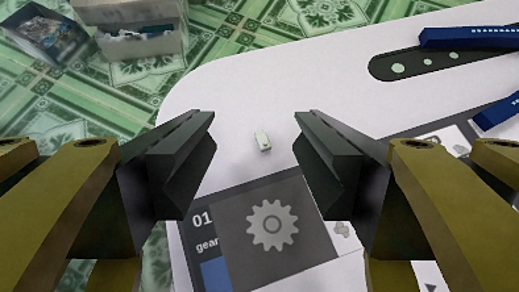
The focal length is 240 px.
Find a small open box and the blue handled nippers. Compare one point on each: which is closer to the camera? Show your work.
Small open box: pixel (73, 45), depth ≈ 49.7 cm
Blue handled nippers: pixel (457, 37), depth ≈ 16.9 cm
Comparison: 16.9 < 49.7
Closer to the camera: blue handled nippers
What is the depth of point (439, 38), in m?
0.169
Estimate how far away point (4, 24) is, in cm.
49.6
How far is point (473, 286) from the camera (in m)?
0.018
